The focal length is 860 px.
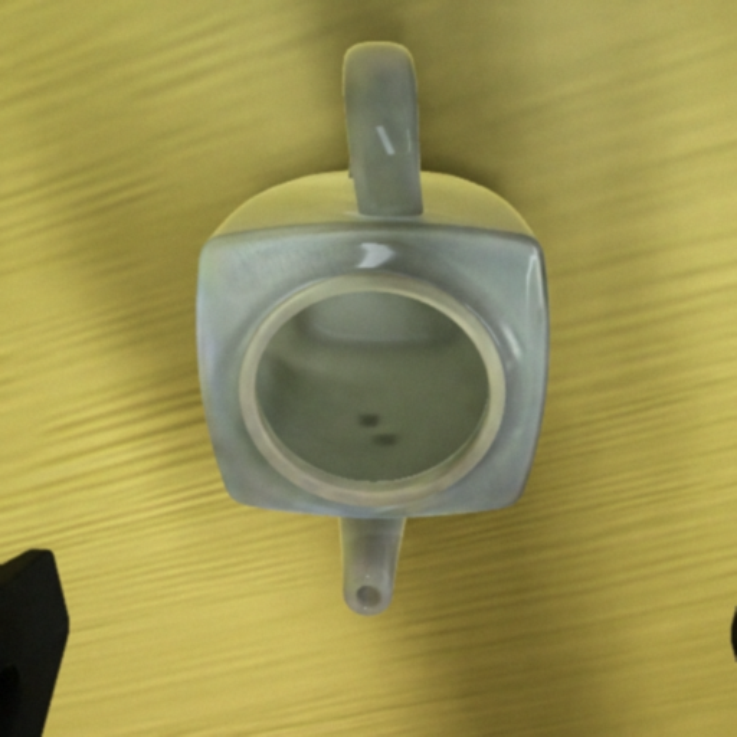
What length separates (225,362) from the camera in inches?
6.07

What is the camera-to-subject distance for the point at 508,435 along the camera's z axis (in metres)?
0.159

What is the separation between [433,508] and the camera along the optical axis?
0.169 metres

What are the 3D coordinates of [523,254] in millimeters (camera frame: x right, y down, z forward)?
(26, -19, 145)

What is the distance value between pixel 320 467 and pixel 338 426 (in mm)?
15

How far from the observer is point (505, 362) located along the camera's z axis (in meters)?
0.151

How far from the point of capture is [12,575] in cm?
10.0

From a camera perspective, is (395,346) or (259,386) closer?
(259,386)

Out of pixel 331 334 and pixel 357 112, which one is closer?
pixel 357 112

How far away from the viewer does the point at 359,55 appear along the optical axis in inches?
5.52

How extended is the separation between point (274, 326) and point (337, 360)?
0.225ft

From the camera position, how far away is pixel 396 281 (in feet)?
0.469

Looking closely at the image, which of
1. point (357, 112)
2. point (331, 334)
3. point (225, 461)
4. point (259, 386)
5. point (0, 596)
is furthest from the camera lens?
point (331, 334)

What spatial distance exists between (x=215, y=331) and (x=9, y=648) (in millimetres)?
68

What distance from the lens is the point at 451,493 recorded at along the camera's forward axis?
0.545 ft

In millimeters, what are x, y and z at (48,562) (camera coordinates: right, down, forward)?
(-41, 25, 110)

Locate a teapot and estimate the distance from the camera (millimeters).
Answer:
(344,288), 144 millimeters

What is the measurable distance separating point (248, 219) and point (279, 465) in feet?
0.150
